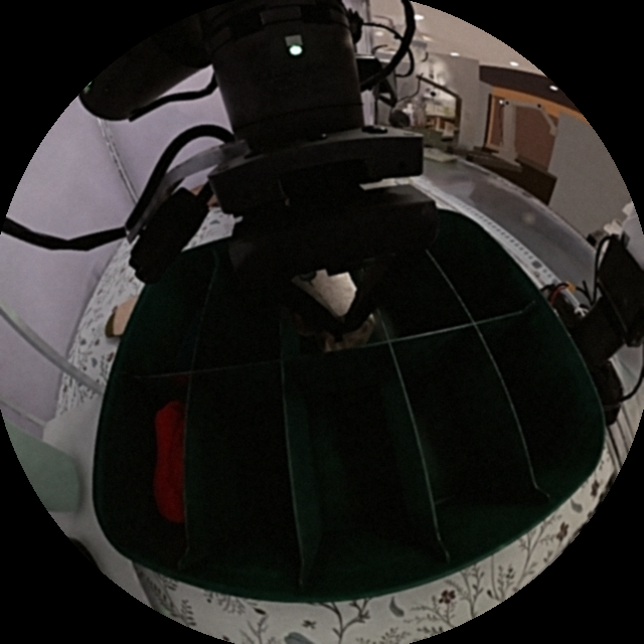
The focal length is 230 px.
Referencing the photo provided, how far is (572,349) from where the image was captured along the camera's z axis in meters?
0.083

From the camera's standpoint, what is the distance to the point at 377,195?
6.6 centimetres

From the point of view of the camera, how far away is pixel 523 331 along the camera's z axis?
0.129 metres

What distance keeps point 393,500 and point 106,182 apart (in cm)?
103.1

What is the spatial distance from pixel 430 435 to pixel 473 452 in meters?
0.039

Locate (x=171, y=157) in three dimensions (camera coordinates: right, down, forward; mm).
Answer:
(-54, -60, 55)

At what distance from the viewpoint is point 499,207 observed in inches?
13.80

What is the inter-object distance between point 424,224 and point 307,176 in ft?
0.177

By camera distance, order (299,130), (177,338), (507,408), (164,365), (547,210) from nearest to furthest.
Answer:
(299,130)
(507,408)
(164,365)
(177,338)
(547,210)

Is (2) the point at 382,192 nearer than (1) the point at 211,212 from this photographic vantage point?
Yes

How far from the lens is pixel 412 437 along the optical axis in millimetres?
96

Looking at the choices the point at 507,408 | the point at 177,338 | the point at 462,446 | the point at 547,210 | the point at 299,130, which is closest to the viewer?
the point at 299,130

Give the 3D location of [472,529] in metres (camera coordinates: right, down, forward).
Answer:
(0.074, 0.102, 0.062)

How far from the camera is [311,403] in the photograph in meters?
0.172

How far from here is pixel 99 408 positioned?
0.144 m

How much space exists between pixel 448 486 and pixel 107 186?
1.053 metres

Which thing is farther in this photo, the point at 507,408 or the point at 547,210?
the point at 547,210

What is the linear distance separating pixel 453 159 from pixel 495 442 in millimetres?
913

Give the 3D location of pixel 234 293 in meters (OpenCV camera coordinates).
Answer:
(-0.089, -0.029, 0.222)

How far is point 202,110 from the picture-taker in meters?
0.488

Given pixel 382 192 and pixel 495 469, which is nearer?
pixel 382 192

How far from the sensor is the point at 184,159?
0.607 metres

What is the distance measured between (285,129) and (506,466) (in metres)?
0.194
